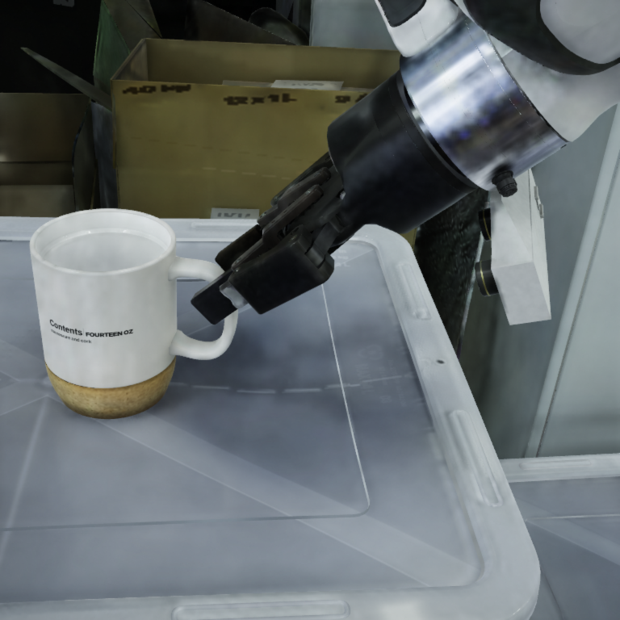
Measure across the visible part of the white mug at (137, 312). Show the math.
Real span ≈ 13.3 cm
Endpoints: (124, 209), (150, 407)
Span in pixels = √((150 − 124)² + (407 − 209)²) = 200 px
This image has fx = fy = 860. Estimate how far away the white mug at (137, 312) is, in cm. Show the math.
Distance from the camera = focal length × real span / span in pixels = 860 × 13.3 / 200 = 57.2 cm
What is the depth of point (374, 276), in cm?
73.1
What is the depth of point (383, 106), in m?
0.435
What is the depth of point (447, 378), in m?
0.599
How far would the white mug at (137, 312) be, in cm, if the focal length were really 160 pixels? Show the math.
Distance from the camera = focal length × real span / span in pixels = 160 × 13.3 / 200 = 10.6 cm
